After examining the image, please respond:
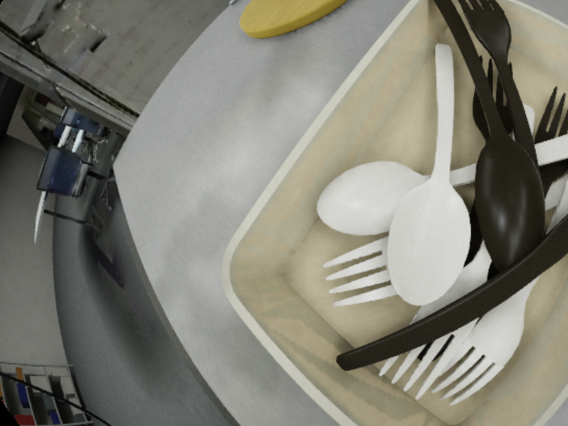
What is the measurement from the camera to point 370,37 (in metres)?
0.14

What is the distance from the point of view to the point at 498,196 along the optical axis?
65 mm

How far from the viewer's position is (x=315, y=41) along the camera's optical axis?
168mm

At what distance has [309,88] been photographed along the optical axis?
15.7 cm

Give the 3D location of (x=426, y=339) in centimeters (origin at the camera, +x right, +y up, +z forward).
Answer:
(5.2, -4.8, 7.2)

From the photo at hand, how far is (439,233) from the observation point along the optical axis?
85mm

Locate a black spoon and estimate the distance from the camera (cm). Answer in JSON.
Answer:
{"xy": [506, 227], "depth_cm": 6.2}

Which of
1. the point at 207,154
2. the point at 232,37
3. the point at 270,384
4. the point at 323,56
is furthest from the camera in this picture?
the point at 232,37

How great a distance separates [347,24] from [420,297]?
202 mm

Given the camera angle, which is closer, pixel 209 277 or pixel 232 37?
pixel 209 277

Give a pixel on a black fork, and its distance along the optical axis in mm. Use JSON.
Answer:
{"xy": [495, 26], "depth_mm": 63}

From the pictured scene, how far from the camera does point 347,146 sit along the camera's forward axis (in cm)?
11.3

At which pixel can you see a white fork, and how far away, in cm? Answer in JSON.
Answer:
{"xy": [501, 329], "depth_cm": 6.3}

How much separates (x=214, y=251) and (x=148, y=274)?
0.09 m

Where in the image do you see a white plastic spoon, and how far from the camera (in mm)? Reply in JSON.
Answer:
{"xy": [345, 208], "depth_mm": 101}

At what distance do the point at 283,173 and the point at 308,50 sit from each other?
131 millimetres

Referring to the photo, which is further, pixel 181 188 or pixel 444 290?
pixel 181 188

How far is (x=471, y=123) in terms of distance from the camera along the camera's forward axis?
0.311 ft

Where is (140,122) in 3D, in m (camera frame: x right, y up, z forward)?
(-0.217, 0.131, 0.311)

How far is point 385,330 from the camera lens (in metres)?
0.10

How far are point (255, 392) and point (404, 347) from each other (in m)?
0.10

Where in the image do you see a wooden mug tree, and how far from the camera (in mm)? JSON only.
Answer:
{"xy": [266, 10], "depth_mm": 198}
